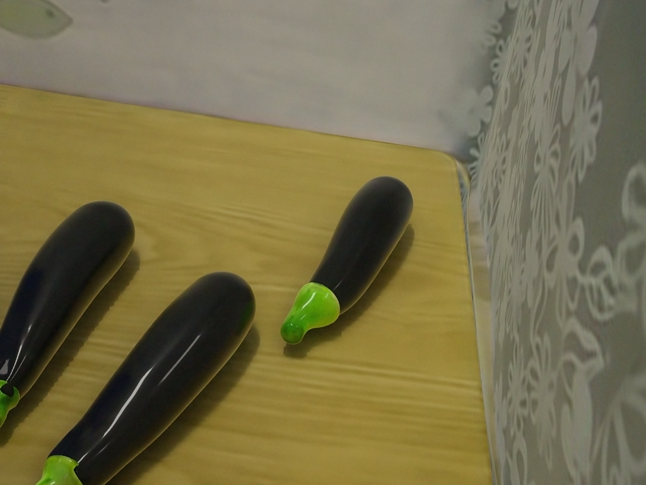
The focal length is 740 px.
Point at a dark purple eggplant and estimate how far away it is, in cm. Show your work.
Pixel: (340, 285)
Endpoints: (325, 250), (373, 279)
Apparent span = sqrt((373 - 325)^2 + (279 - 250)^2) = 56 px
True span ≈ 3.4 cm
Depth = focal length * true span / apparent span = 740 * 3.4 / 56 = 44.9 cm
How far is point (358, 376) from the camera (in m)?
0.40
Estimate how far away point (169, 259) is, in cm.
46.3
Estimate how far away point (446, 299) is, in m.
0.46
